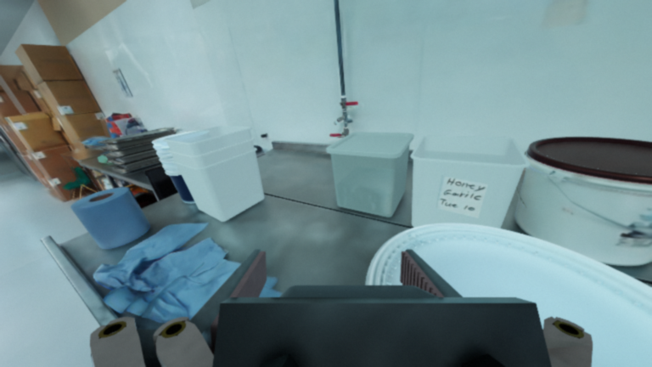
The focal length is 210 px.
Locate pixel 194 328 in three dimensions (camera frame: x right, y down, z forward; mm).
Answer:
(-40, 44, 64)

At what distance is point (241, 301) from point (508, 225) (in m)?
0.82

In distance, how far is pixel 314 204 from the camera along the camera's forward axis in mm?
848

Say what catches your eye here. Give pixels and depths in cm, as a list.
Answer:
- blue paper towel roll [109, 217]: 69.1 cm
- crumpled blue paper towel [160, 269]: 57.4 cm
- square tub [370, 179]: 68.1 cm

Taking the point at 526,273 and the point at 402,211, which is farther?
the point at 402,211

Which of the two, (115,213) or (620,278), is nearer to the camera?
(620,278)

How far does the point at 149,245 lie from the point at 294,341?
896mm

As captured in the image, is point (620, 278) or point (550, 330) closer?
point (550, 330)

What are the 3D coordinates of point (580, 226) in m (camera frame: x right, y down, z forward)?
(0.569, 0.096, 0.475)

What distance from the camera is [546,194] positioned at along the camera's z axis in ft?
1.69

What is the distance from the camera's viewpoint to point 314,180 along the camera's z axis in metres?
1.05

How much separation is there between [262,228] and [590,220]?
0.84 m

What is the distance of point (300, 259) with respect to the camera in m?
0.59

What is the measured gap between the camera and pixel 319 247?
2.046ft

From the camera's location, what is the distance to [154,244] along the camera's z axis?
69.1cm

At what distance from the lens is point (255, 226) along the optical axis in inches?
29.67

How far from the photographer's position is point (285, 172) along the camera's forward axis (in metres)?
1.20

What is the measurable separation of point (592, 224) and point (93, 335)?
0.76m
